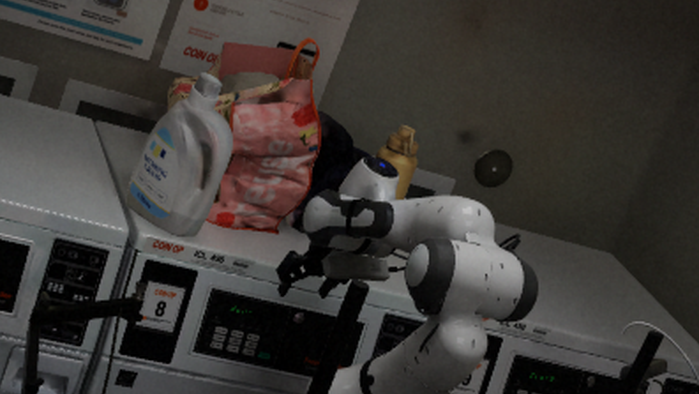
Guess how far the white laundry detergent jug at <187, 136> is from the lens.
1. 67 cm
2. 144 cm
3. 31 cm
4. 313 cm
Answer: 4
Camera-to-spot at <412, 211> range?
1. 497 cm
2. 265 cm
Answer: 2
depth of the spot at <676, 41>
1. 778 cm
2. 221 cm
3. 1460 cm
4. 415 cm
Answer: 4
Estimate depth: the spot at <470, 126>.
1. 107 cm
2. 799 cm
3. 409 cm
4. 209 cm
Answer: 3
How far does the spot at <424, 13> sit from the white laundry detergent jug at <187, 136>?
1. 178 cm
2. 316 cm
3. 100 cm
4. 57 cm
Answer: 3
